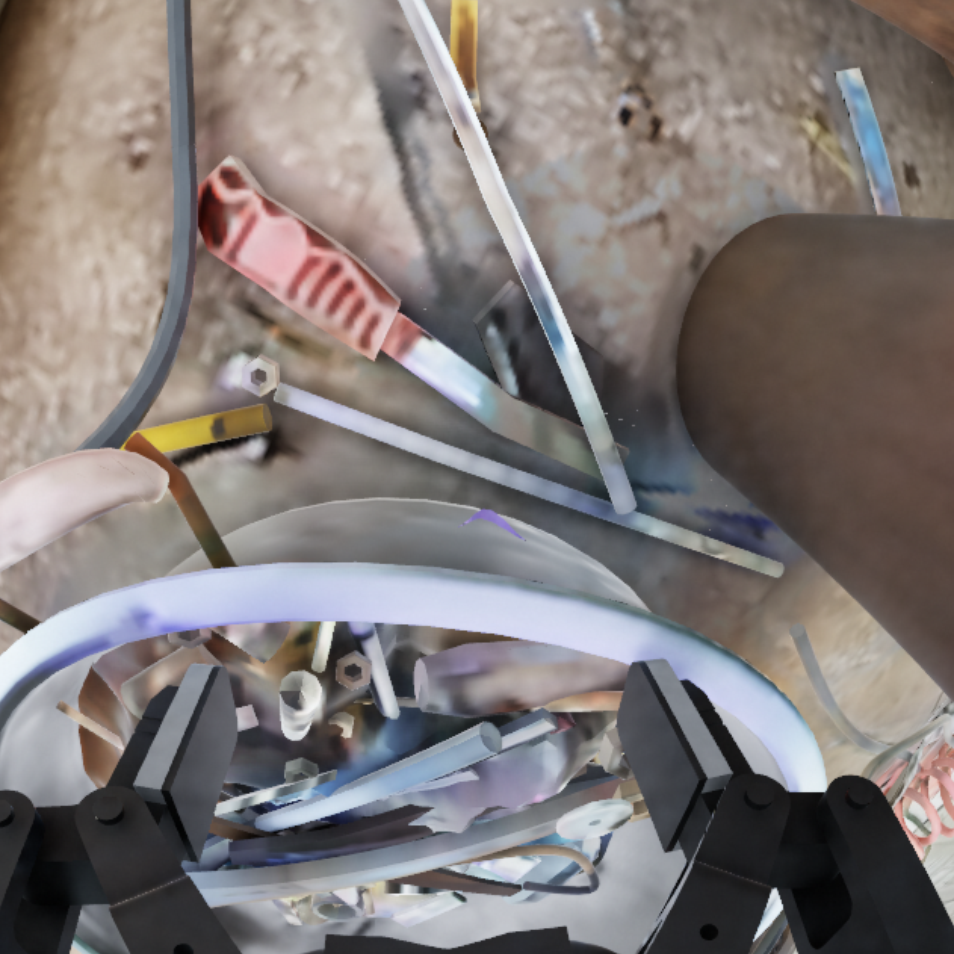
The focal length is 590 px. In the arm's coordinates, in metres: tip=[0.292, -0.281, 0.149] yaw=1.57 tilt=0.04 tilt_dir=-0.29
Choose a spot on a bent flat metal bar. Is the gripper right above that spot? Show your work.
Bent flat metal bar: pixel (472, 847)
Going straight down, the gripper lands at: (425, 552)
Gap right in the image ≈ 0.021 m
Gap up in the image ≈ -0.120 m
Image right, in the arm's axes = (cos(yaw), sin(yaw)) = (cos(1.57), sin(1.57)) = (0.001, 1.000)
Image up, in the arm's axes = (-sin(yaw), cos(yaw)) = (-1.000, 0.001)
Move = gap right × image right + gap up × image up = 0.021 × (0.001, 1.000) + (-0.120) × (-1.000, 0.001) = (0.120, 0.021) m
Goal = tip + move = (0.292, -0.281) + (0.120, 0.021) = (0.412, -0.260) m
Length of the move = √(0.120² + 0.021²) = 0.122 m
Lined up (within 0.02 m)? 0.122 ≥ 0.02, so no
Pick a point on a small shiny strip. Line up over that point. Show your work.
Small shiny strip: pixel (868, 150)
Going straight down, the gripper lands at: (425, 552)
Gap right in the image ≈ 0.201 m
Gap up in the image ≈ 0.153 m
Image right, in the arm's axes = (cos(yaw), sin(yaw)) = (cos(1.57), sin(1.57)) = (0.001, 1.000)
Image up, in the arm's axes = (-sin(yaw), cos(yaw)) = (-1.000, 0.001)
Move = gap right × image right + gap up × image up = 0.201 × (0.001, 1.000) + 0.153 × (-1.000, 0.001) = (-0.153, 0.201) m
Goal = tip + move = (0.292, -0.281) + (-0.153, 0.201) = (0.139, -0.080) m
Length of the move = √((-0.153)² + 0.201²) = 0.253 m
Lined up before the move (within 0.02 m)? 0.253 ≥ 0.02, so no
